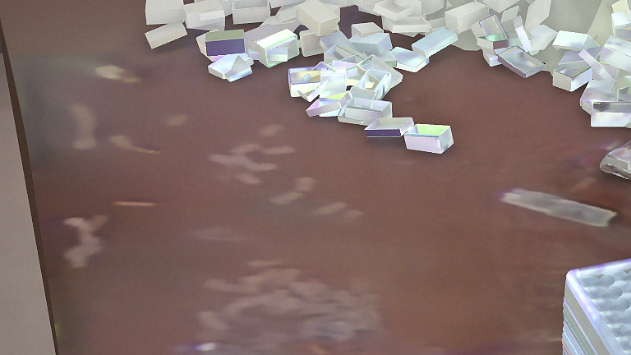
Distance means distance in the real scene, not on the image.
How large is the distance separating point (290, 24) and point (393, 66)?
10.0 centimetres

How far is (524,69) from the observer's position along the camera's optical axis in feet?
4.326

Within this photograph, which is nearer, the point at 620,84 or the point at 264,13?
the point at 620,84

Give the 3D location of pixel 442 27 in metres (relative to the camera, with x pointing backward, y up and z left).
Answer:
(-1.360, 0.107, -0.091)

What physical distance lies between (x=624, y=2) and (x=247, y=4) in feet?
1.001

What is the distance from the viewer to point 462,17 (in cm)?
134.6

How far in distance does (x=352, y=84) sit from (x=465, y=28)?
0.099 m

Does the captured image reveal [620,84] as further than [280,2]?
No

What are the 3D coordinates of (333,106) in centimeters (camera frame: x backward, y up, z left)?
(-127.5, 4.8, -1.2)

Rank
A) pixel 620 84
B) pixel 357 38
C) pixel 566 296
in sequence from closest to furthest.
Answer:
pixel 566 296 → pixel 620 84 → pixel 357 38

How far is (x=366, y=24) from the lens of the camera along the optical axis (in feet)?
4.528

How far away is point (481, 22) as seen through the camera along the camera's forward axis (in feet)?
4.405

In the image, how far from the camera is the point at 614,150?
3.899 feet

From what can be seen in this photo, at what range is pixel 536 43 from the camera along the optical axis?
1.328m

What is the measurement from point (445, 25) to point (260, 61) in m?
0.138

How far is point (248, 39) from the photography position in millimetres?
1362

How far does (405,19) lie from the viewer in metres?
1.369
